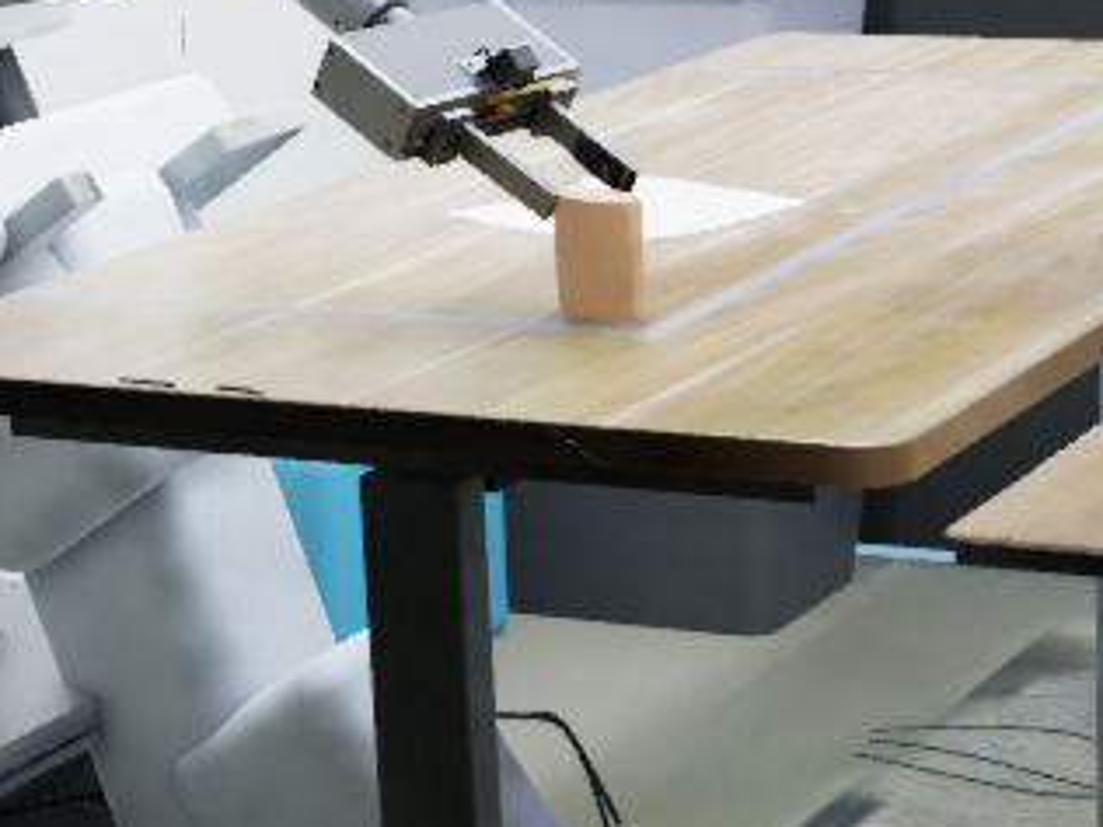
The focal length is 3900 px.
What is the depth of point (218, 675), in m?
3.212
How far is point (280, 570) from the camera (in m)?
3.302
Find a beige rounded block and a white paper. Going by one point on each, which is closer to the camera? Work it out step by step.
Beige rounded block: at (609, 277), depth ≈ 247.6 cm
White paper: at (671, 218), depth ≈ 281.1 cm
Comparison: 247.6 < 281.1
Closer to the camera: beige rounded block
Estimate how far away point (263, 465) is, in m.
3.321
